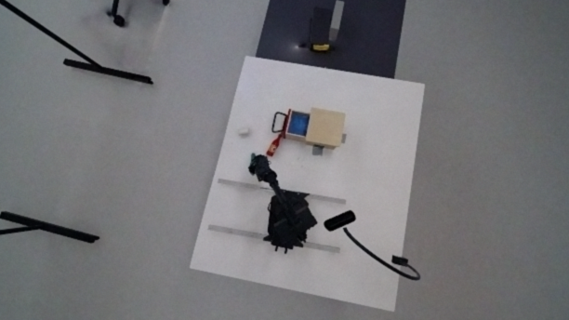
Seen from the camera, the wooden drawer box at (325, 126) lies at a depth of 93.7 cm.
The distance between the camera and pixel (406, 121) comes out to 104.3 cm.
The straight-line distance between pixel (284, 104) and the wooden drawer box at (325, 126) is 25.1 cm.
Pixel (403, 263) appears at a camera distance of 90.1 cm.
The depth of pixel (284, 104) is 106.4 cm.
The 3D distance between pixel (406, 121) and pixel (278, 73) comes to 65.5 cm.
Along the camera's viewing axis, pixel (278, 73) is 108.9 cm out.
